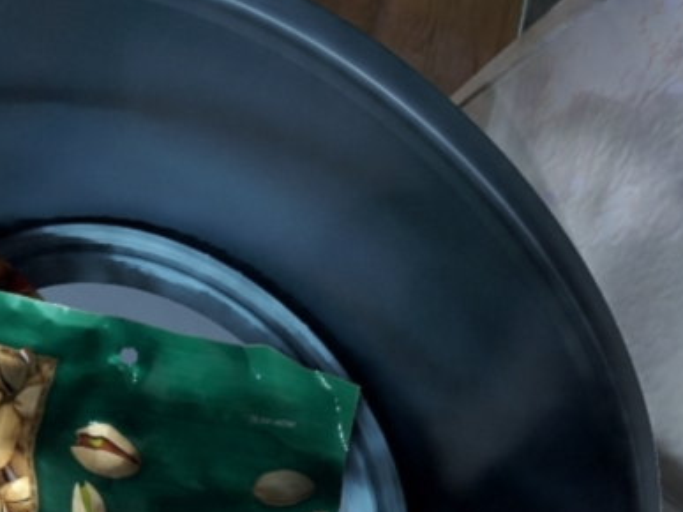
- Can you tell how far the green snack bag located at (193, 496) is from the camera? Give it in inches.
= 5
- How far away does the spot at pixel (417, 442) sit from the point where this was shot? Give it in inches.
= 6
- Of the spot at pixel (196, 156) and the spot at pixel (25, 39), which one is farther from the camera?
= spot at pixel (196, 156)
